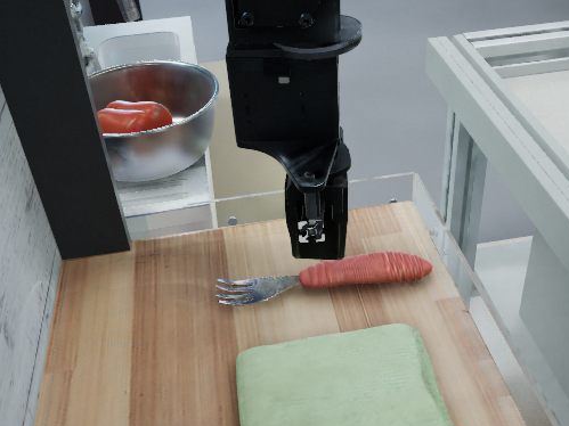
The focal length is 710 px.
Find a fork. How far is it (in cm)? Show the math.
Position in the image: (262, 289)
Edges: (225, 291), (428, 261)
Size in the image = sqrt((428 - 225)^2 + (291 - 261)^2) = 205 px
True size: about 12.6 cm
Distance from the camera = focal length * true size / size in the image = 710 * 12.6 / 205 = 43.6 cm
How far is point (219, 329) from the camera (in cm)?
41.3
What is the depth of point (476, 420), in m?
0.36
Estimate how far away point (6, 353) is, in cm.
33.8
